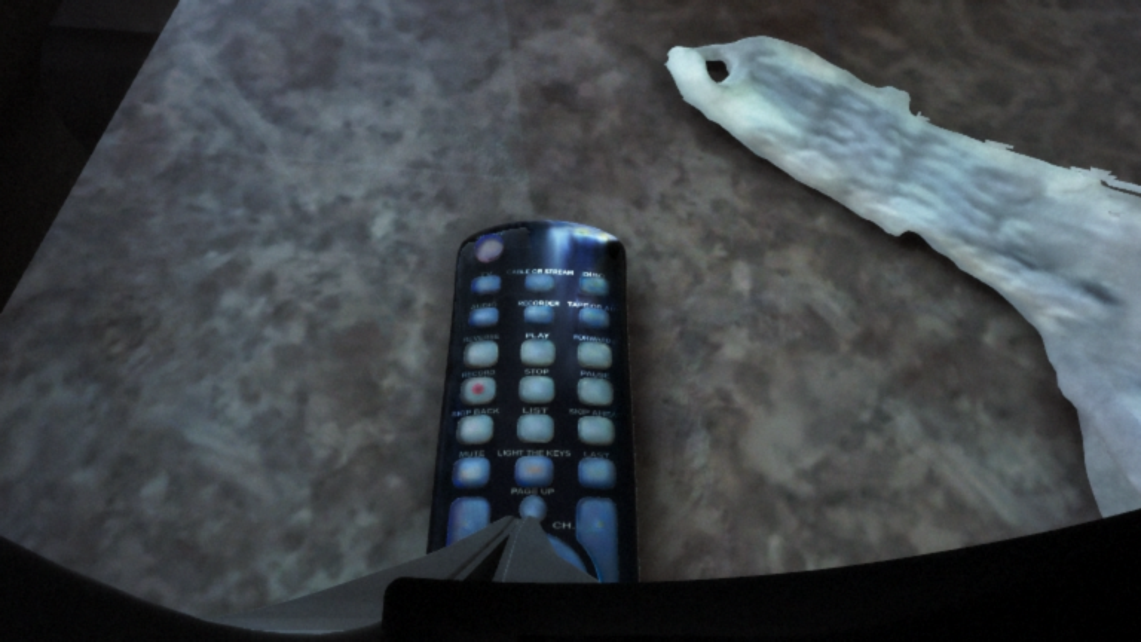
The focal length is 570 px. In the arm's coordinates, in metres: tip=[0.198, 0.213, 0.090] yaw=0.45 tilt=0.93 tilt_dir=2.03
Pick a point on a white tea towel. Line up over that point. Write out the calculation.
White tea towel: at (1018, 231)
Where the gripper would land: (528, 540)
Error right in the image ≈ 0.144 m
Error up in the image ≈ 0.089 m
Image right, in the arm's axes = (cos(yaw), sin(yaw)) = (cos(0.45), sin(0.45)) = (0.900, 0.435)
Image up, in the arm's axes = (-sin(yaw), cos(yaw)) = (-0.435, 0.900)
Move = error right · image right + error up · image up = 0.144 · (0.900, 0.435) + 0.089 · (-0.435, 0.900) = (0.091, 0.143) m
Target = tip + move = (0.198, 0.213) + (0.091, 0.143) = (0.289, 0.356) m
Length of the move = √(0.091² + 0.143²) = 0.169 m
Lined up already (within 0.02 m)? 0.169 ≥ 0.02, so no
